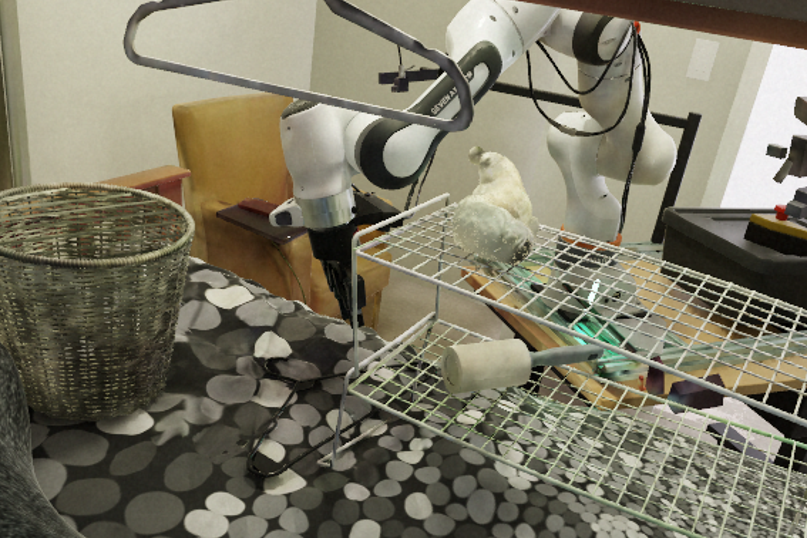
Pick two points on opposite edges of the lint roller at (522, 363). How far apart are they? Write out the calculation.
Real size ≈ 5.6 cm
Endpoints: (520, 340), (525, 382)
Apparent size = √((525 − 520)² + (382 − 340)²) = 42 px
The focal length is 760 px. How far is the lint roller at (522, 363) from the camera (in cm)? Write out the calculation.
Depth = focal length × real size / apparent size = 760 × 5.6 / 42 = 101.3 cm
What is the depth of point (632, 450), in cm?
121.8
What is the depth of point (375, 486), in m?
1.05
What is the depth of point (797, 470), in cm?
219.7
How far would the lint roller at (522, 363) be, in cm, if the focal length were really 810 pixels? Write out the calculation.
Depth = focal length × real size / apparent size = 810 × 5.6 / 42 = 108.0 cm
